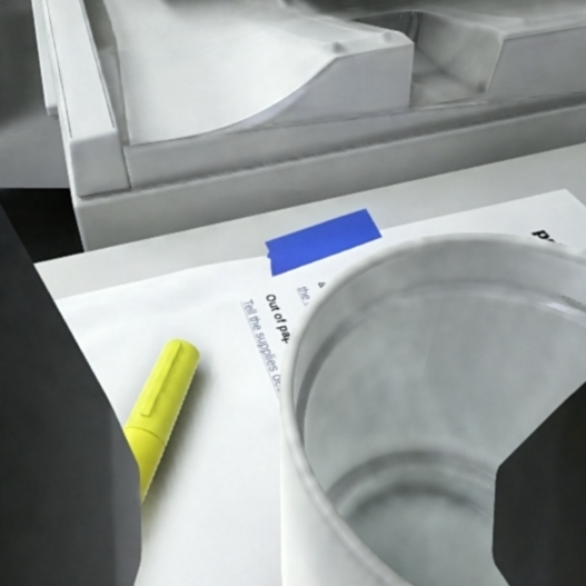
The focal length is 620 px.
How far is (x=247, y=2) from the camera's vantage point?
0.441 meters

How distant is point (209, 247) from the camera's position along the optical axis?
1.020ft

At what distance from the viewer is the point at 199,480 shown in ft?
0.734

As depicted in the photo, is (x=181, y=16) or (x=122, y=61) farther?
(x=181, y=16)

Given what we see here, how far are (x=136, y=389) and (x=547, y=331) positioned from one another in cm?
16.0

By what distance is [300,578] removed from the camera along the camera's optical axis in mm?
128

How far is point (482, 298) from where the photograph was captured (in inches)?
6.05

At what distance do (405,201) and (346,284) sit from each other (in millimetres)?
214

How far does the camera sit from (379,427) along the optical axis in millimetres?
188

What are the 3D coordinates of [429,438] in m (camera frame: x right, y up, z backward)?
(0.042, -0.045, -0.198)

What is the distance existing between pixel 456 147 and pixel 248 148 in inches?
5.09

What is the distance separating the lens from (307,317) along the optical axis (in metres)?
0.126

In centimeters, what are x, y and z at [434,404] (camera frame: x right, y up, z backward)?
(4.1, -3.2, -18.5)

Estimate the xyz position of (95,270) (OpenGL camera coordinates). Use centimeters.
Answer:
(-9.7, 1.1, -29.8)

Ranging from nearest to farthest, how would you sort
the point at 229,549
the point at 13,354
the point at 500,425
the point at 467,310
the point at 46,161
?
the point at 13,354 < the point at 467,310 < the point at 500,425 < the point at 229,549 < the point at 46,161

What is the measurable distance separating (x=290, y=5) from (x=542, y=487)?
0.437 meters

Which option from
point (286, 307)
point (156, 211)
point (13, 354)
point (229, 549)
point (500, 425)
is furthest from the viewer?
point (156, 211)

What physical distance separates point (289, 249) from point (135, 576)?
0.809ft

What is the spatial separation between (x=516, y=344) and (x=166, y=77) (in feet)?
0.909

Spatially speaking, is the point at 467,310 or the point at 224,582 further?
the point at 224,582

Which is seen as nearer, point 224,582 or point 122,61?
point 224,582

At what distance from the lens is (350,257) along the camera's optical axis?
12.09 inches

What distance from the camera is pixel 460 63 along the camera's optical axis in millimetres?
372
